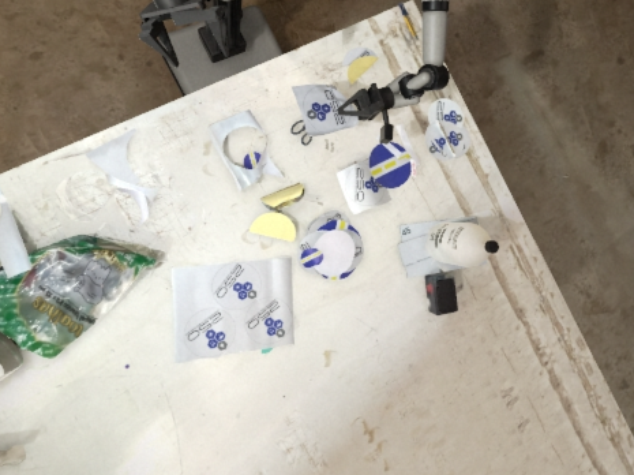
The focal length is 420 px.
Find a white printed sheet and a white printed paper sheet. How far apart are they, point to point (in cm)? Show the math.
White printed sheet: at (352, 187), depth ≈ 117.9 cm
White printed paper sheet: at (321, 103), depth ≈ 101.0 cm
Gap across the image ≈ 21.2 cm
Depth gap = 117.9 − 101.0 = 16.9 cm
Straight-line distance = √(gap across the image² + depth gap²) = √(21.2² + 16.9²) = 27.1 cm
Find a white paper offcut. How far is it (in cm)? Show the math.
Pixel: (237, 120)
Edge pixels: (230, 116), (256, 179)
Apparent size = √((256 − 230)² + (179 − 116)²) = 68 px
Physical size ≈ 18.2 cm
Distance = focal length × physical size ÷ apparent size = 420 × 18.2 ÷ 68 = 112.4 cm
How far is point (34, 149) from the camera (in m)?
1.75
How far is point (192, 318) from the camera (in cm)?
104.2
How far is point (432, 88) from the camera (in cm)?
102.0
